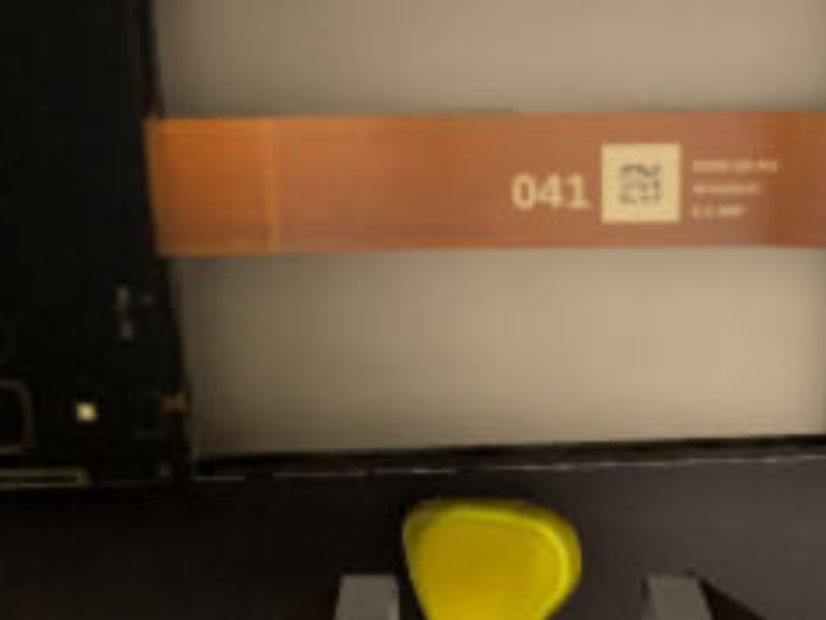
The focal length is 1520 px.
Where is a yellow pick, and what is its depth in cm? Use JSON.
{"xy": [474, 611], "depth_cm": 21.7}
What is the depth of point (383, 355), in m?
0.20
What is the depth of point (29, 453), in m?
0.20
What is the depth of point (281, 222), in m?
0.19
